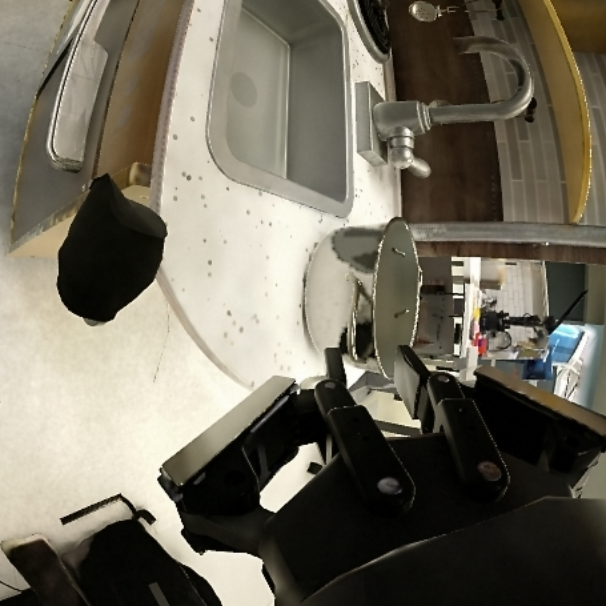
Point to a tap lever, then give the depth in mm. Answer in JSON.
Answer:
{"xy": [414, 164], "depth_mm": 339}

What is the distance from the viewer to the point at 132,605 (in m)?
0.42

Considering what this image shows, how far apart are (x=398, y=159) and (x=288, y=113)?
0.13 m

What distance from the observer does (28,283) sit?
19.40 inches

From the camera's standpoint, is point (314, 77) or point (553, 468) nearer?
point (553, 468)

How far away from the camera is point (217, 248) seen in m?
0.18

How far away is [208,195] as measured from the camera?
17.1 cm

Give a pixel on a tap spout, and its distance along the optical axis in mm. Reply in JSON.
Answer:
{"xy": [497, 48], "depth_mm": 240}

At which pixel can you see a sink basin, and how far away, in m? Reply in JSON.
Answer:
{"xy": [291, 40], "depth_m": 0.315}

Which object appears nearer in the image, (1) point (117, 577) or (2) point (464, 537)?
(2) point (464, 537)

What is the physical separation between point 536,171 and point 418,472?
427 millimetres

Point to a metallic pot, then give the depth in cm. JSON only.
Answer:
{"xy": [352, 267], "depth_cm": 22.8}

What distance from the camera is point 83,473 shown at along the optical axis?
577 millimetres

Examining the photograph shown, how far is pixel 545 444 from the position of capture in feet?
0.28

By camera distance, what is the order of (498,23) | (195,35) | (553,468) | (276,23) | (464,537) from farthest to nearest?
(498,23) → (276,23) → (195,35) → (553,468) → (464,537)

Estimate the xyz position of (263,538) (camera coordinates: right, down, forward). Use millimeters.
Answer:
(-9, 52, 62)

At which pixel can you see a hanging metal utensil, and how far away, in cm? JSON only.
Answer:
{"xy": [438, 11], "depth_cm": 34.4}

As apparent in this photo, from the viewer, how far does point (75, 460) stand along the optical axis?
565mm

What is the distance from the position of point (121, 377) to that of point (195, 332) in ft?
2.10

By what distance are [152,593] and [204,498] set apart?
2.448 feet

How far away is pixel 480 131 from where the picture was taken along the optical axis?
0.39 meters

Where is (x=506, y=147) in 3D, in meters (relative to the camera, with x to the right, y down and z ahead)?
(0.266, -0.204, 0.353)
